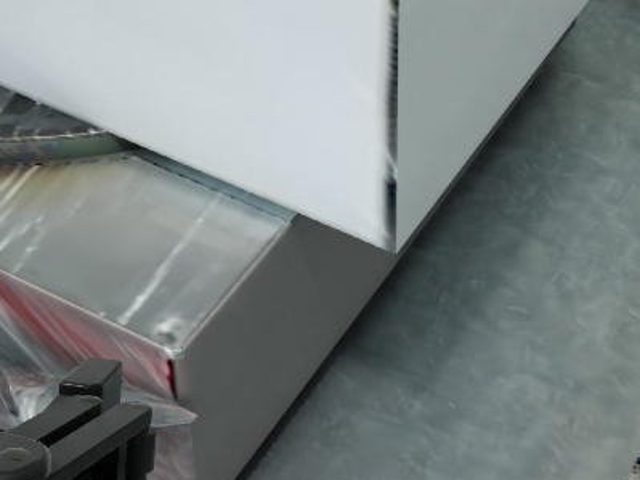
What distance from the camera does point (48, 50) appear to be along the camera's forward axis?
0.49 metres

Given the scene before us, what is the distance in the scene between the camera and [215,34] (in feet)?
1.44

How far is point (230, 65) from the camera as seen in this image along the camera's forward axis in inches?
17.48

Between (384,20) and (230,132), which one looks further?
(230,132)

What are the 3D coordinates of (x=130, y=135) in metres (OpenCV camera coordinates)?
(-0.075, -0.041, 0.503)

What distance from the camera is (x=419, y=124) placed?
438 millimetres

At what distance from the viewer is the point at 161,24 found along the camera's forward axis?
449 mm

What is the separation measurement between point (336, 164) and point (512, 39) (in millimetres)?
100

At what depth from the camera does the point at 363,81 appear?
414 millimetres

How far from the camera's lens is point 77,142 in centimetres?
51.1

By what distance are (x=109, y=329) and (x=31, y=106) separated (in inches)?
4.48

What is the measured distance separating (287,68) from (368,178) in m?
0.05

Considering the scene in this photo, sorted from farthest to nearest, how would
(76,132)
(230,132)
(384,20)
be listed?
(76,132)
(230,132)
(384,20)

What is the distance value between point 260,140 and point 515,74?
12.1 centimetres

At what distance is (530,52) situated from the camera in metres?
0.53

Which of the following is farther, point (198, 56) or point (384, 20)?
point (198, 56)

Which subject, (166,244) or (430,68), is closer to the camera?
(430,68)

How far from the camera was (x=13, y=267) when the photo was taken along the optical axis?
0.47 metres

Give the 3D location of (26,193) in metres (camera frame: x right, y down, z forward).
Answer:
(-0.115, -0.018, 0.502)

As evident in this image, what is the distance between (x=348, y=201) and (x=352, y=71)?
61mm

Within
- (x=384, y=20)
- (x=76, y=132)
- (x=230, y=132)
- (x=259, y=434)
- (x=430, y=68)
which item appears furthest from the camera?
(x=259, y=434)

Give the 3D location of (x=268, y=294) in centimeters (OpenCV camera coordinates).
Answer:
(-2.0, 2.2, 50.0)

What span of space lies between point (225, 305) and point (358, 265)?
131 millimetres
